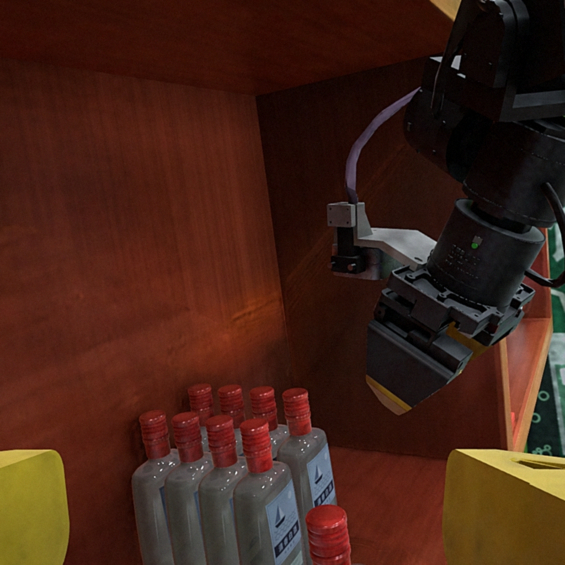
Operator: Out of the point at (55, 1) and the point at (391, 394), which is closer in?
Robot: The point at (55, 1).
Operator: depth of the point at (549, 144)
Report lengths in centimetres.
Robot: 29.4 centimeters.
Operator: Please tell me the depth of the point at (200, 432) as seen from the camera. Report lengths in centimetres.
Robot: 46.9 centimeters.
